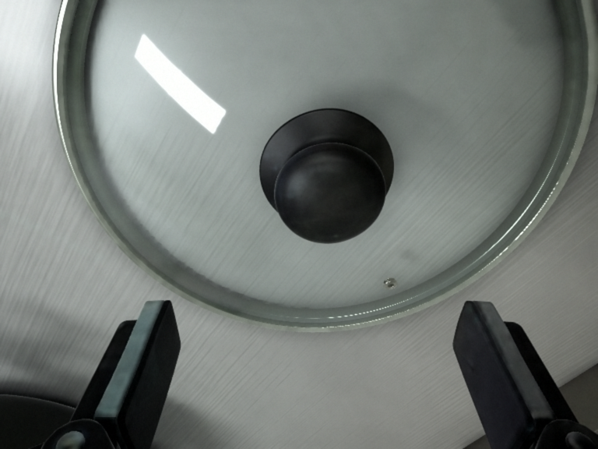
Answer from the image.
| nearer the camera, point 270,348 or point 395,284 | point 395,284 |
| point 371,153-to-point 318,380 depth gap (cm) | 14 |
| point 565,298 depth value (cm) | 28 |
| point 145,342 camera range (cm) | 10 |
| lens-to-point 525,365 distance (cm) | 10 |
